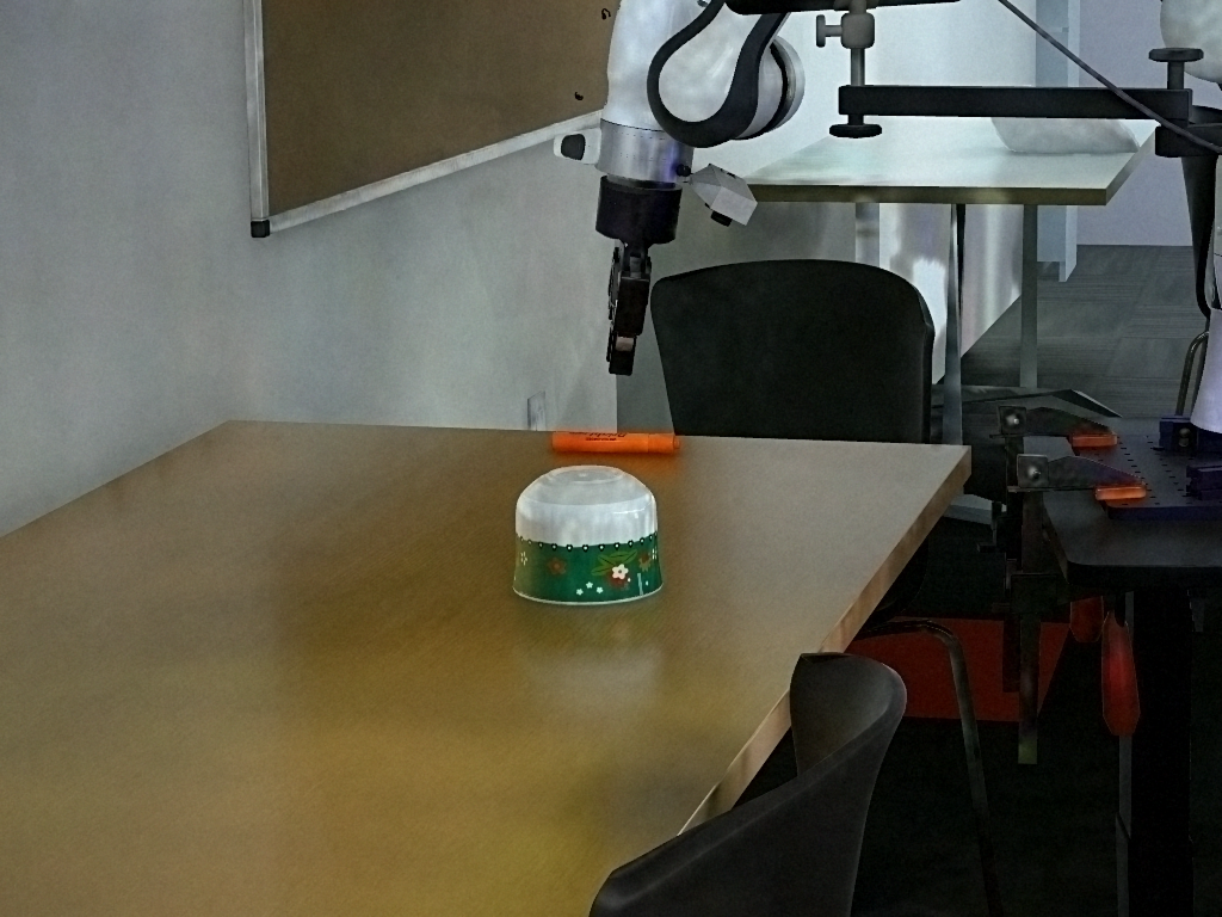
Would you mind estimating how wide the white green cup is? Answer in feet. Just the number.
0.4
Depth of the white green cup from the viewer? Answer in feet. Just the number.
7.9
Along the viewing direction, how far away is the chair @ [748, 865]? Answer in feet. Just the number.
5.3
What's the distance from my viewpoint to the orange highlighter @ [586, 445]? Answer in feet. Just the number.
9.8
